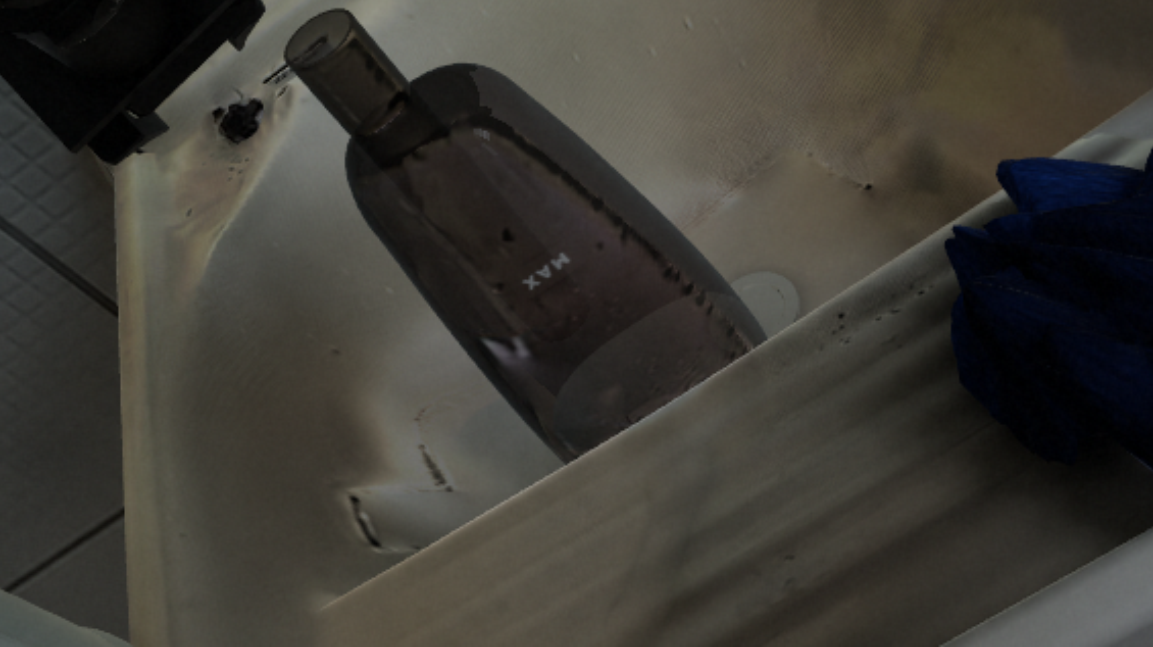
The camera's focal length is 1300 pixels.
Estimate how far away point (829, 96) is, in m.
0.721
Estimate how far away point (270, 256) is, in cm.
66.8
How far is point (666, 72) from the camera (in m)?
0.756
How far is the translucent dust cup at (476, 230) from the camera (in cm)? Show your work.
Physical span: about 9.5 cm
Edge pixels: (413, 283), (584, 140)
Span in pixels = sqrt((584 - 413)^2 + (283 - 140)^2) = 223 px
Distance = focal length * physical span / span in pixels = 1300 * 9.5 / 223 = 55.4 cm
